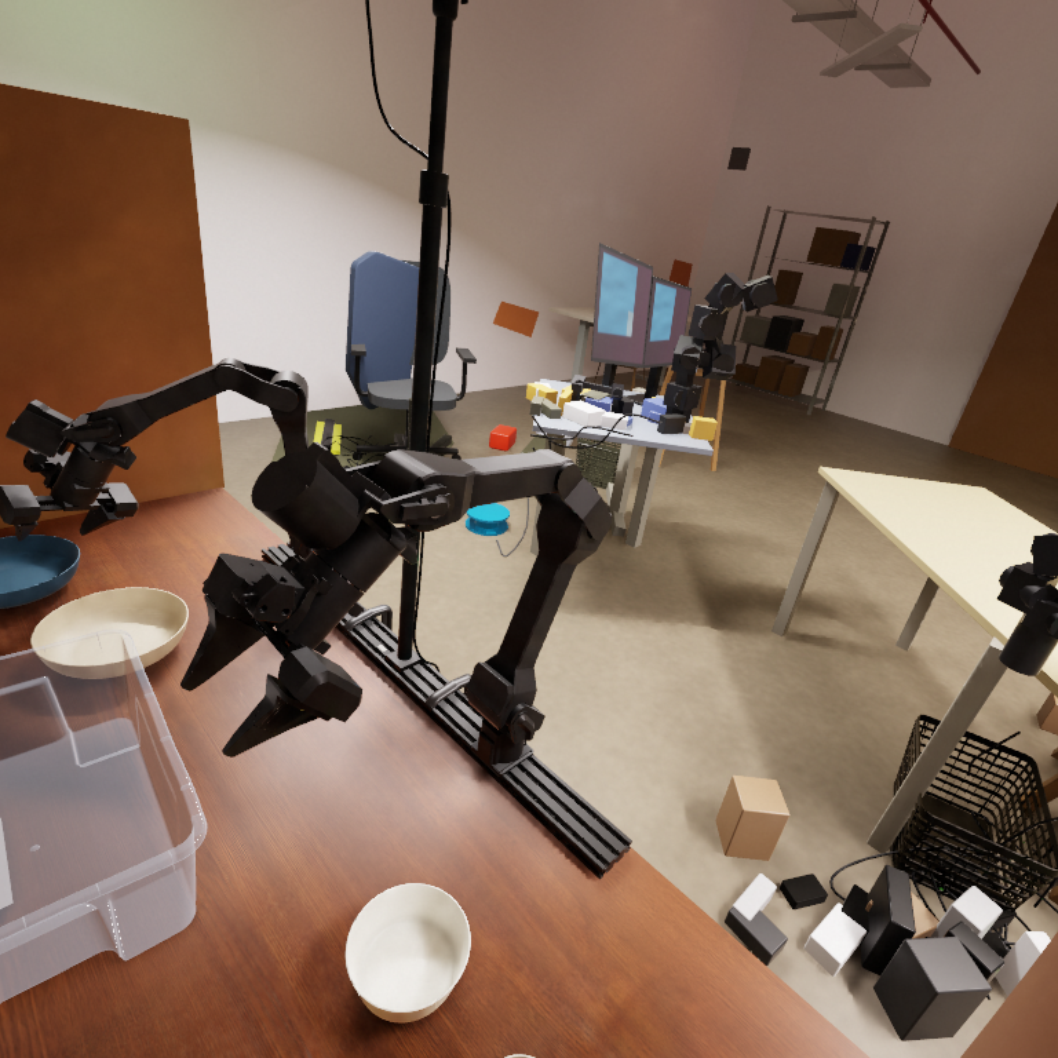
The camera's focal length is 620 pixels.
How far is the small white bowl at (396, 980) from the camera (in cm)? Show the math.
Real span ≈ 12.1 cm
Edge pixels: (363, 906), (450, 993)
Span in the image = √((450 − 363)² + (993 − 906)²) = 123 px
Distance = focal length × real span ÷ span in the image = 620 × 12.1 ÷ 123 = 61.0 cm
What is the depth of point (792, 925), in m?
1.489
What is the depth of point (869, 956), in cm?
139.7
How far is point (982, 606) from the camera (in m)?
1.504
